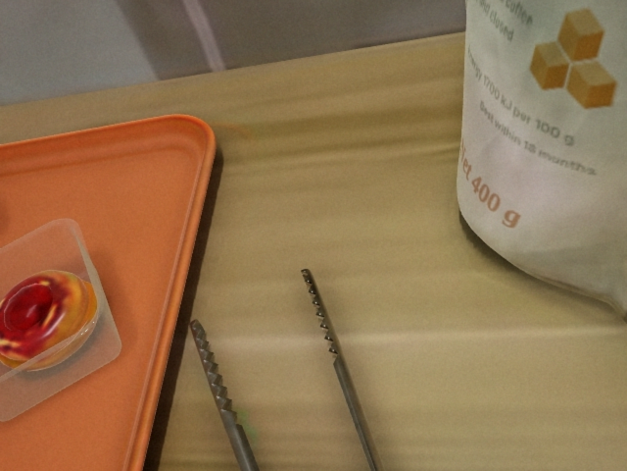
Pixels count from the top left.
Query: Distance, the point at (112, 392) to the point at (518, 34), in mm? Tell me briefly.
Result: Roughly 191 millimeters in a straight line.
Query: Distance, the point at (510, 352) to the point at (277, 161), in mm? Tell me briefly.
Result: Roughly 147 millimeters in a straight line.
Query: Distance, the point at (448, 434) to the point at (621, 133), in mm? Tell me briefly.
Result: Roughly 105 millimeters in a straight line.
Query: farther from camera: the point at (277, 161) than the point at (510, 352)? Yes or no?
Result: yes
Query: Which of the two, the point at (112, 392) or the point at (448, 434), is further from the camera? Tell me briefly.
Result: The point at (112, 392) is deeper.
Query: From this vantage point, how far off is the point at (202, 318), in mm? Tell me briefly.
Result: It's roughly 266 millimeters from the lens.
